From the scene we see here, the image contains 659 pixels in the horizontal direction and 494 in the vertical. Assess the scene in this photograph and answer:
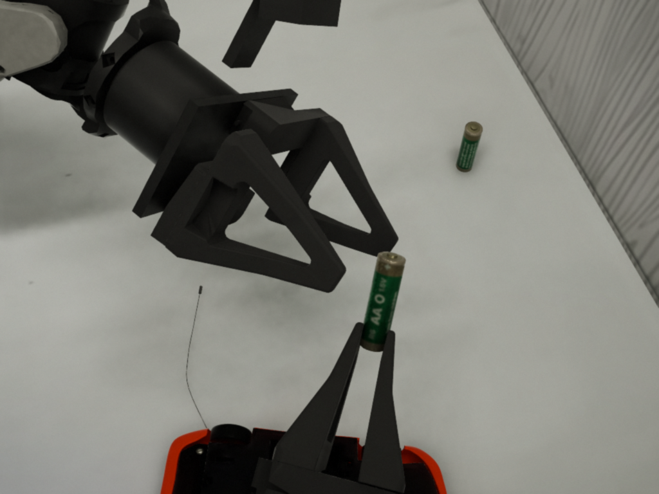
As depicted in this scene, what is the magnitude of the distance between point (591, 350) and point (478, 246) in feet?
0.38

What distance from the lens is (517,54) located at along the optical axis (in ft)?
2.45

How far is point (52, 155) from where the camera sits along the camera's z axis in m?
0.68

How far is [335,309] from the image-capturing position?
606mm

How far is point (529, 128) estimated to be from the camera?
0.70 metres

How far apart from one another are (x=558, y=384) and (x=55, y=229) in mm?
400

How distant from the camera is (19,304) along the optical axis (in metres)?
0.60

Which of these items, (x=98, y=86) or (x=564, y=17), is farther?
(x=564, y=17)

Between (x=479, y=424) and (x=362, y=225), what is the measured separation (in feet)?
0.60

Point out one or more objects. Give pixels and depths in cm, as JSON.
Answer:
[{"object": "green battery", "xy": [381, 312], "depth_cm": 39.7}]

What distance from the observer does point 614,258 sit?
63.5 cm

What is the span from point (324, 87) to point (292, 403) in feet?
0.98

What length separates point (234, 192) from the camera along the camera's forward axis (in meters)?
0.37

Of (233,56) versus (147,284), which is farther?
(147,284)

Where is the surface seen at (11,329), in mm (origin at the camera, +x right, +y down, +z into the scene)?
(-232, 60, 592)

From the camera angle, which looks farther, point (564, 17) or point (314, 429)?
point (564, 17)

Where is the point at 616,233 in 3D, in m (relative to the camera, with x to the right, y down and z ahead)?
(0.232, -0.011, 0.655)

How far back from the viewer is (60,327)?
0.59 meters
